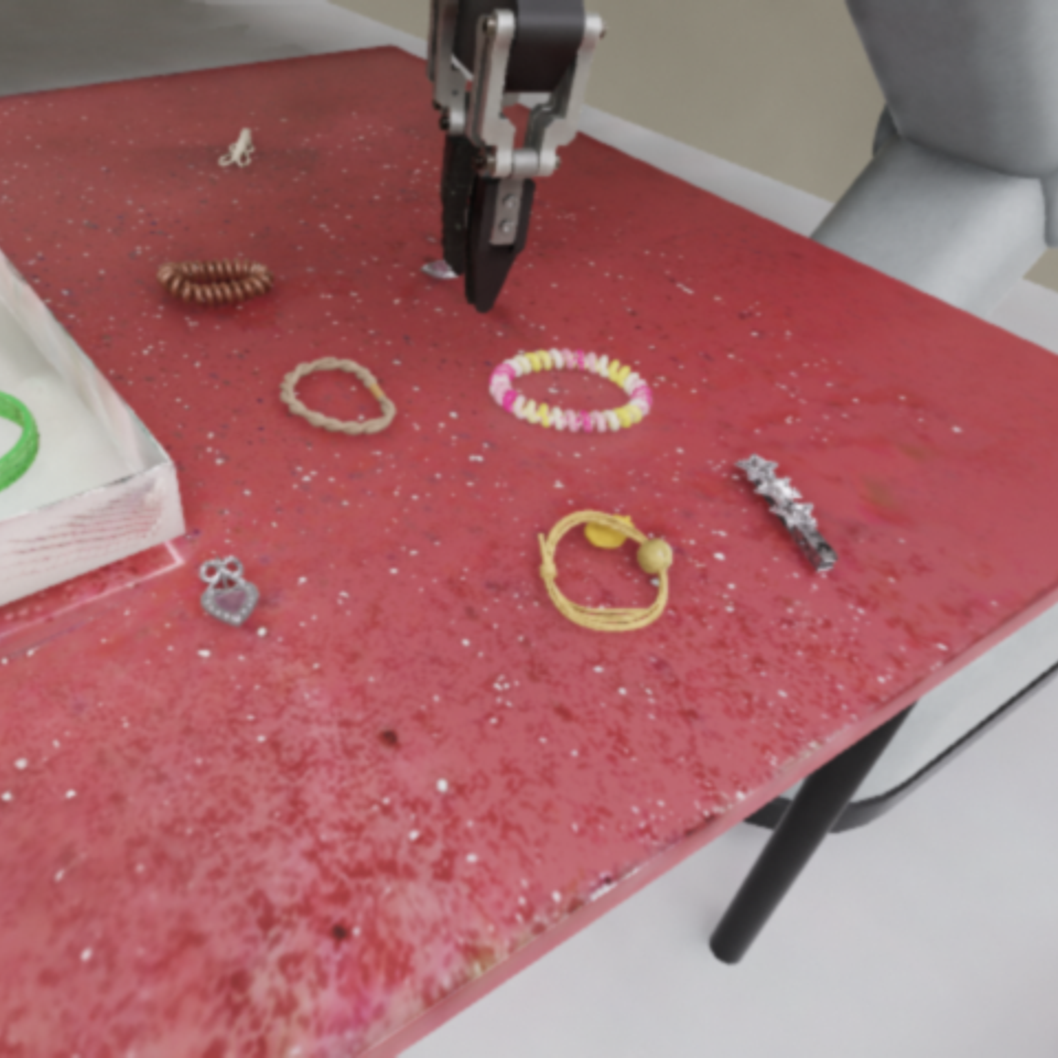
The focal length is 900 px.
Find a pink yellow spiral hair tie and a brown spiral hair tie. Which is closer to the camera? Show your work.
Pink yellow spiral hair tie: at (642, 400), depth ≈ 42.9 cm
Brown spiral hair tie: at (166, 274), depth ≈ 48.4 cm
Comparison: 42.9 < 48.4
Closer: pink yellow spiral hair tie
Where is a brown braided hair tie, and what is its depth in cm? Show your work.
Location: (380, 424)
Opposite edges: (279, 388), (392, 401)
Span in pixels = sqrt((392 - 279)^2 + (401 - 388)^2) = 114 px
True span ≈ 5.4 cm
Depth = focal length * true span / span in pixels = 900 * 5.4 / 114 = 42.6 cm
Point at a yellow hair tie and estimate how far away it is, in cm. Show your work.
Location: (651, 558)
Opposite edges: (540, 570), (665, 570)
Span in pixels = 665 - 540 = 125 px
True span ≈ 4.8 cm
Depth = focal length * true span / span in pixels = 900 * 4.8 / 125 = 34.6 cm
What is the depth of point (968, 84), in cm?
68.9
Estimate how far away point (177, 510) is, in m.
0.35
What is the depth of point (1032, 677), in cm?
92.0
